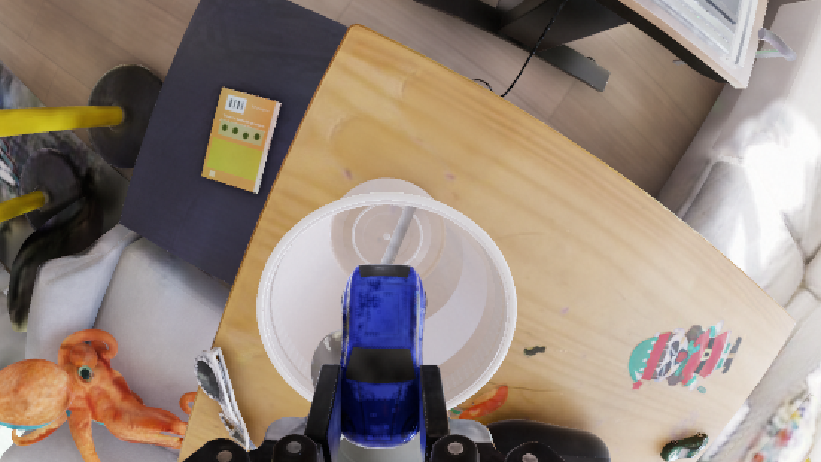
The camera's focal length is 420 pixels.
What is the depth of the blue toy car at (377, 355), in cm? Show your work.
True span ~ 2.9 cm
Edge pixels: (341, 355), (422, 357)
Span in the image = sqrt((422 - 341)**2 + (357 - 355)**2) = 81 px
Depth = focal length * true span / span in the image = 420 * 2.9 / 81 = 15.0 cm
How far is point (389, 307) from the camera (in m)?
0.147
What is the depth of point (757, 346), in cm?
36.0
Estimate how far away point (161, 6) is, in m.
1.074
